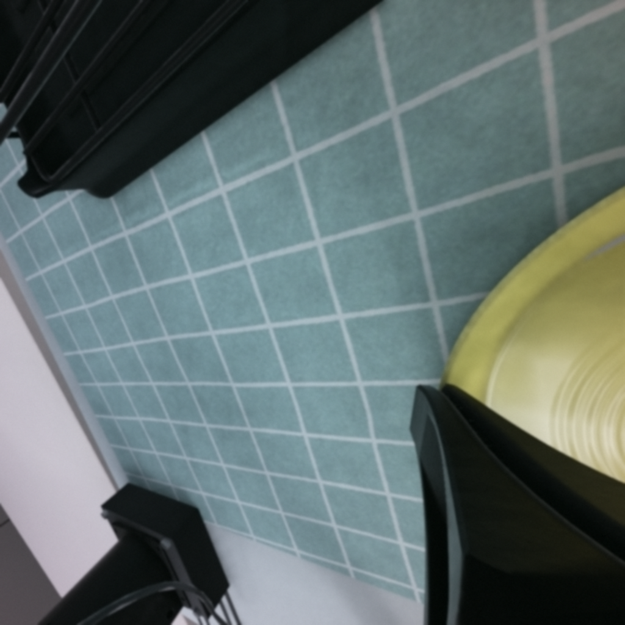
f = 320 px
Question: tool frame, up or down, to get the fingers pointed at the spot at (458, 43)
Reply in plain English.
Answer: In the gripper's own frame, the vertical direction toward the spot at (458, 43) is up.

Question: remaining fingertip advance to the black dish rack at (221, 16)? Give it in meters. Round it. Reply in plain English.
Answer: Along the tool axis, the black dish rack at (221, 16) sits beyond the tool tip by 0.05m.

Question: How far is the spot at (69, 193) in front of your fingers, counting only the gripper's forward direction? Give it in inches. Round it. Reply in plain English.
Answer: The along-axis distance from the fingertips to the spot at (69, 193) works out to 7in.

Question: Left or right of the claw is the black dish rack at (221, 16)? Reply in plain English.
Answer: To line up with the black dish rack at (221, 16), the gripper must shift left.

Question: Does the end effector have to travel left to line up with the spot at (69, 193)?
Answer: Yes.

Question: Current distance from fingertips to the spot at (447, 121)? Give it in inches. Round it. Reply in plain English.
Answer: Distance from the claw tips to the spot at (447, 121) is estimated at 4in.

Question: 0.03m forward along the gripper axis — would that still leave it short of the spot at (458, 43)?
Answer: Yes.

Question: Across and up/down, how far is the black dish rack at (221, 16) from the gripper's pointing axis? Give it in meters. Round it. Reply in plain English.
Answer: To line the gripper up with the black dish rack at (221, 16) in its own frame, it should move 0.07m left and 0.12m up.

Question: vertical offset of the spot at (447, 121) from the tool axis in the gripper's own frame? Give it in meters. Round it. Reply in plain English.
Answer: For the arm to point straight at the spot at (447, 121), its up/down shift in the gripper's frame is 0.09m up.

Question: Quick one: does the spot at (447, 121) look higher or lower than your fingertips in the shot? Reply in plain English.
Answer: In the shot, the spot at (447, 121) appears higher than the fingertips.

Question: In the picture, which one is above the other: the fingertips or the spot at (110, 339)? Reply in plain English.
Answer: The spot at (110, 339) appears above the fingertips in the picture.

